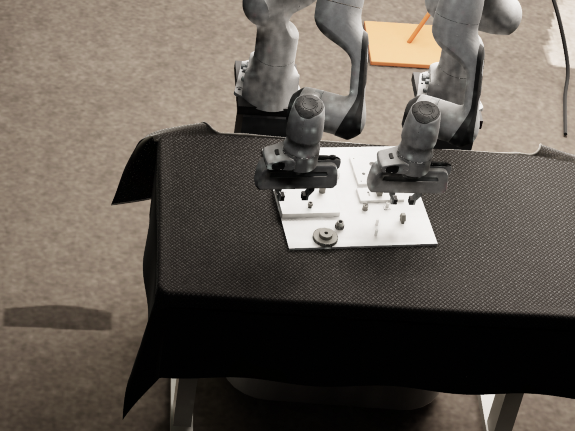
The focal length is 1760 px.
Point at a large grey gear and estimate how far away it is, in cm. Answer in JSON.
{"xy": [327, 238], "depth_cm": 434.7}
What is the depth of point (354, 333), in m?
4.27
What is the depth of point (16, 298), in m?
5.20
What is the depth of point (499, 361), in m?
4.36
